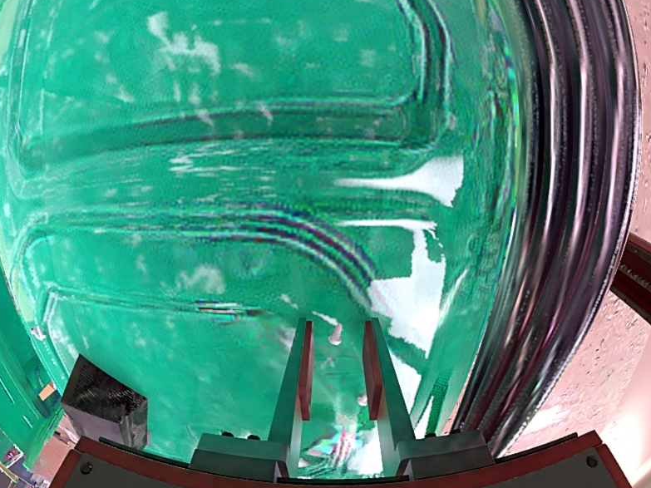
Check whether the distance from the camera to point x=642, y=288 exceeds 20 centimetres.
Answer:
yes
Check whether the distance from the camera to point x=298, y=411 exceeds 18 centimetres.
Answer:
no
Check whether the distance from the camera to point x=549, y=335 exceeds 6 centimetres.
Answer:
yes
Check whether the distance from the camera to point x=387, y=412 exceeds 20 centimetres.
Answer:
no
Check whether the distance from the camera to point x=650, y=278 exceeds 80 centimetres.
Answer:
no
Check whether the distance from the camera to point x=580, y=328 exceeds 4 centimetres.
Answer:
yes
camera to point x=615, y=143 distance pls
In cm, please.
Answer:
around 6.7 centimetres
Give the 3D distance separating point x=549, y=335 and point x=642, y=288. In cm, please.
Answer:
around 64.1 centimetres
